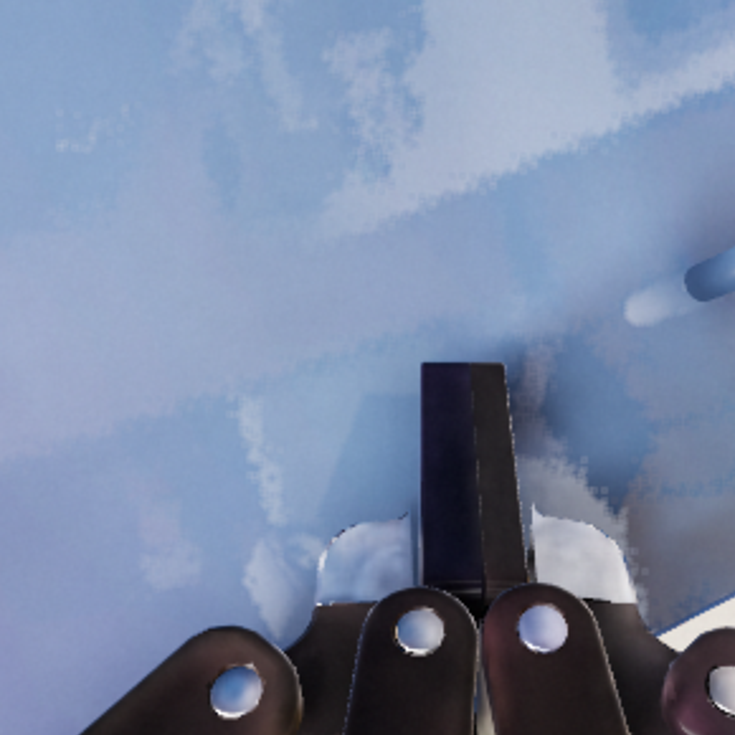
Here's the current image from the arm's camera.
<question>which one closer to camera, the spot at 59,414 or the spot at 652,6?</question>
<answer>The spot at 59,414</answer>
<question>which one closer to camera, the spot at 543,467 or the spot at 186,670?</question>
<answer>The spot at 186,670</answer>
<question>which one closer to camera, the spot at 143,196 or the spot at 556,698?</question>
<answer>The spot at 556,698</answer>
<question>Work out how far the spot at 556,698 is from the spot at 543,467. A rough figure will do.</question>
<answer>6 cm</answer>
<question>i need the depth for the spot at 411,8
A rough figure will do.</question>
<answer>15 cm</answer>
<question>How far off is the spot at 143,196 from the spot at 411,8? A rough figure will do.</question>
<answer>6 cm</answer>
